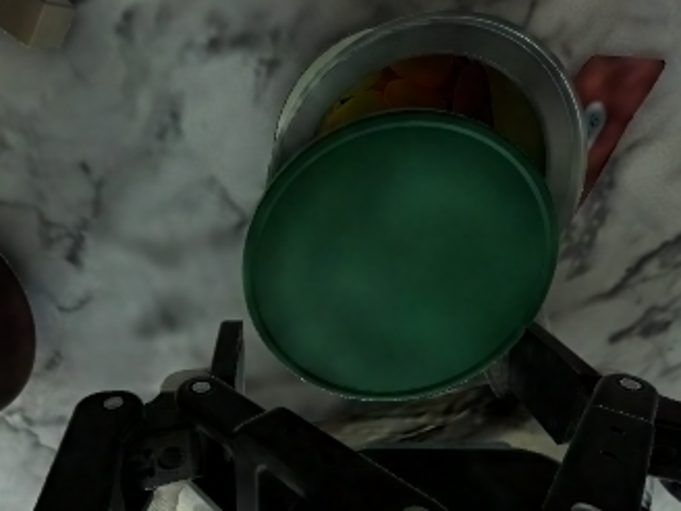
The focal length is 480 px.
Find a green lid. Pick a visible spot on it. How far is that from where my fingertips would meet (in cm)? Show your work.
Where the fingertips would meet: pixel (367, 329), depth: about 16.9 cm
Green lid: pixel (464, 250), depth: about 13.4 cm
Ahead = object depth - fingertip depth = 13.4 - 16.9 = -3.5 cm
Right of the fingertips: about 2.1 cm
Down from the fingertips: about -2.2 cm
Total distance = sqrt(ahead^2 + right^2 + down^2) = sqrt((-3.5)^2 + 2.1^2 + (-2.2)^2) = 4.6 cm
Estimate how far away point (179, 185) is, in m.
0.193
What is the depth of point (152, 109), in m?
0.178
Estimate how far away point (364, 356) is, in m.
0.152
